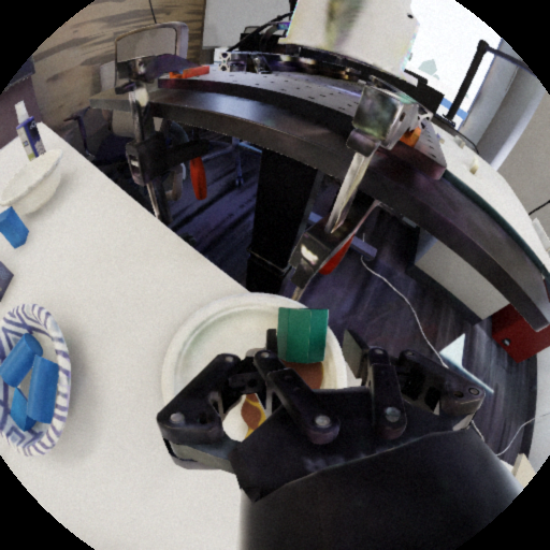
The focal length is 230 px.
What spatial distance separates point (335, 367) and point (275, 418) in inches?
4.73

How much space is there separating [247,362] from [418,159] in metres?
0.169

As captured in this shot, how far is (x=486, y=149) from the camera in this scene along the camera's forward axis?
699 millimetres

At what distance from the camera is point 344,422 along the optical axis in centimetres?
6.6

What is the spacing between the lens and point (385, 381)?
0.079 meters

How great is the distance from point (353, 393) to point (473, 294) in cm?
153.1

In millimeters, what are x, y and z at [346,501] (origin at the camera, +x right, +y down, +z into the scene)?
(12, 37, 22)

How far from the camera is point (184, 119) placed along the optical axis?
0.469 ft

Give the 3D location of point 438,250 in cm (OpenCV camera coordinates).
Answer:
(91.6, -13.5, 103.2)

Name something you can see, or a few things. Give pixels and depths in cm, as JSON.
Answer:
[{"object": "blue blocks", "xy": [31, 347], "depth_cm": 11.8}, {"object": "blue block", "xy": [23, 230], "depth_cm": 19.0}, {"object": "green eight sided block", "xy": [298, 331], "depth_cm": 15.8}, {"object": "white bowl", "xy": [39, 190], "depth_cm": 20.4}, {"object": "white flat panel", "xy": [469, 181], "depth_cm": 13.2}]

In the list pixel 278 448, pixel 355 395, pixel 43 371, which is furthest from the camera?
pixel 43 371

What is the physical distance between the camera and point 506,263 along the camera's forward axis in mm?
92

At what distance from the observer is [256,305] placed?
7.72 inches

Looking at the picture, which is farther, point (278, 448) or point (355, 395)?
point (355, 395)

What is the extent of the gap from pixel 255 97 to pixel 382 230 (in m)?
1.548

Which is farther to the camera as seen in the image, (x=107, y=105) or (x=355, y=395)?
(x=107, y=105)

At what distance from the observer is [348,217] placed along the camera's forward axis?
0.144m

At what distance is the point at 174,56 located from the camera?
123 millimetres
